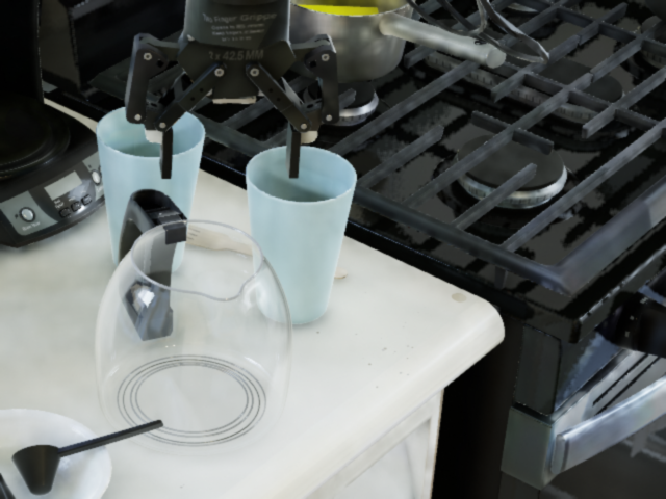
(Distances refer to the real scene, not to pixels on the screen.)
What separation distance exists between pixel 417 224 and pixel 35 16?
392 millimetres

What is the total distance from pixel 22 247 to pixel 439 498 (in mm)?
459

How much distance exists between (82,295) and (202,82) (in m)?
0.328

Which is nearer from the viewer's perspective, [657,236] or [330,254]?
[330,254]

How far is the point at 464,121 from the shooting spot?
2023mm

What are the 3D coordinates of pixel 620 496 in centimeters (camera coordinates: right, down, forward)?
(28.5, 24.4, 199.6)

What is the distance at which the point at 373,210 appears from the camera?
5.779 ft

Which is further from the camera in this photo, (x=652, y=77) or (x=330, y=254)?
(x=652, y=77)

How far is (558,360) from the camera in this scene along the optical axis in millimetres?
1718

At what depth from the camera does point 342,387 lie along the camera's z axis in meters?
1.588

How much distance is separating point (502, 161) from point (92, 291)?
44.0 centimetres

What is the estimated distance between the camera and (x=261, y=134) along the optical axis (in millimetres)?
1971

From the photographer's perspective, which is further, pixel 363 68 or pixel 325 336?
pixel 363 68

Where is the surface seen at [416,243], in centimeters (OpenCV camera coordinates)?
(7.4, -0.5, 177.3)

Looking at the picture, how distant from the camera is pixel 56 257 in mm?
1715

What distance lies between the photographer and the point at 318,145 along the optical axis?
196.2cm

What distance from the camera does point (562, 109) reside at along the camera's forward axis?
2.020 meters
